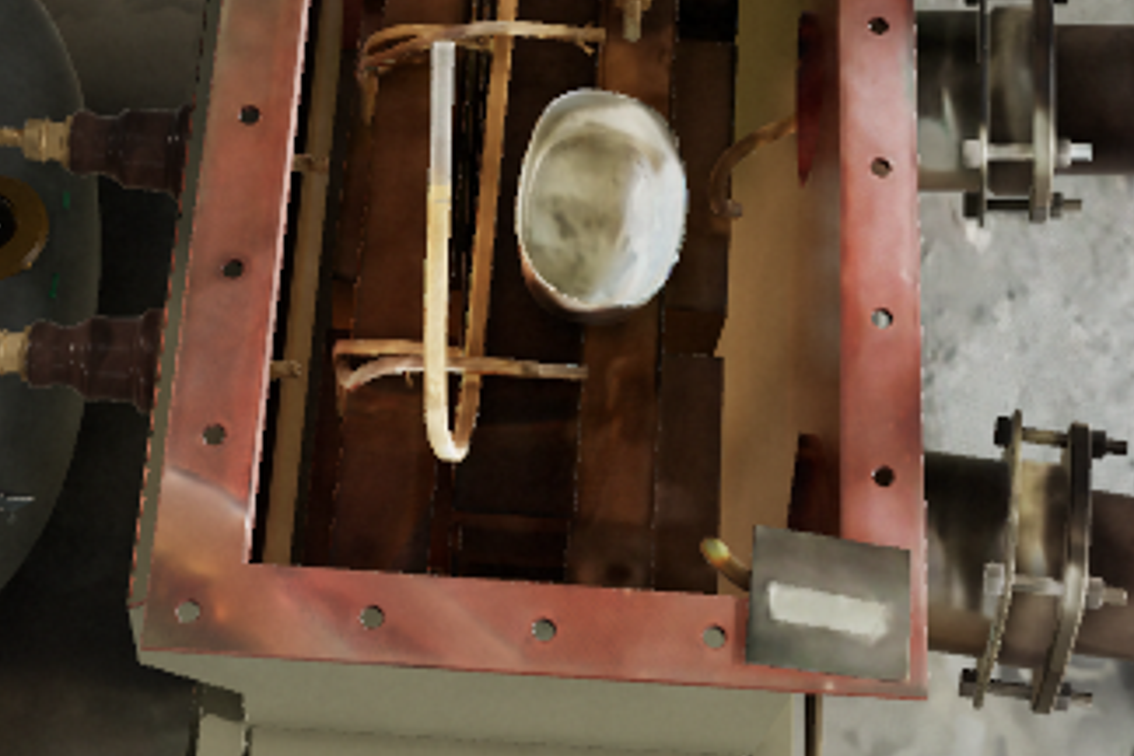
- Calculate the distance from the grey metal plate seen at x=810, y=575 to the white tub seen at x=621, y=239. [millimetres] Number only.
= 240
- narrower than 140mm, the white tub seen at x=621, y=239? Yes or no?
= Yes.
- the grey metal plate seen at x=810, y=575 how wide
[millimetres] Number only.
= 74
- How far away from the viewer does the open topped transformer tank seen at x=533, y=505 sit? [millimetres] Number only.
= 1185
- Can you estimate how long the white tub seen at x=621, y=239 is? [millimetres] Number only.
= 124
